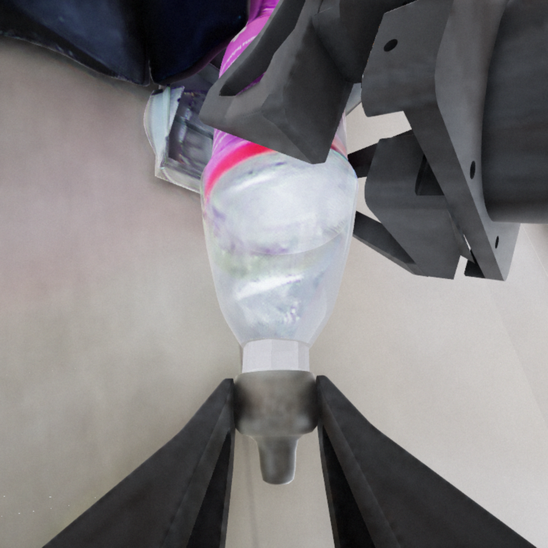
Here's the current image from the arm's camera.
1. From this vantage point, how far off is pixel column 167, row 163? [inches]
About 5.9 in
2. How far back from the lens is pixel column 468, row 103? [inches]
About 2.6 in
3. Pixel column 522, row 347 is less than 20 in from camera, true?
Yes
